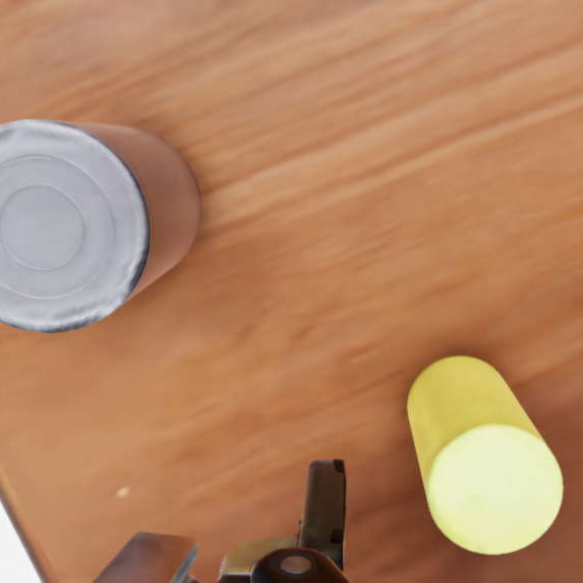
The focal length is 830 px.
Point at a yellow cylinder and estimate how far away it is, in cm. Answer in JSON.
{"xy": [486, 499], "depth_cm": 17.9}
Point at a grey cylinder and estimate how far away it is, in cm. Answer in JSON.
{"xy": [30, 222], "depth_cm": 16.6}
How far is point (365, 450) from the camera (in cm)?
24.1
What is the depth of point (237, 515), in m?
0.244
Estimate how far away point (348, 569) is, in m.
0.247
